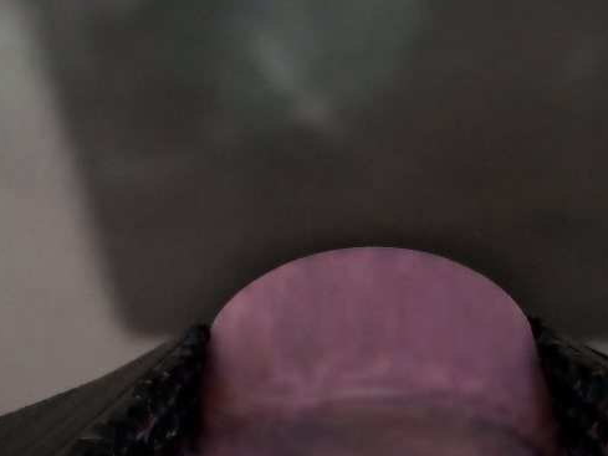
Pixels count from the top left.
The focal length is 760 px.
> What depth would a depth sensor at the camera report for pixel <244, 411>? Report lengths in cm.
That's 9 centimetres.
> how far away is pixel <244, 411> from pixel <524, 395>
Report lengths in cm.
My estimate is 4 centimetres.
> What depth does the camera see pixel <543, 112> at? Report lengths in cm.
About 10 centimetres.
> Estimate the camera's range to pixel <592, 77>. Report lengths in cm.
Looks like 10 centimetres.
> Distance of pixel <547, 88> from the lens? Report lengths in cm.
10 centimetres or so.
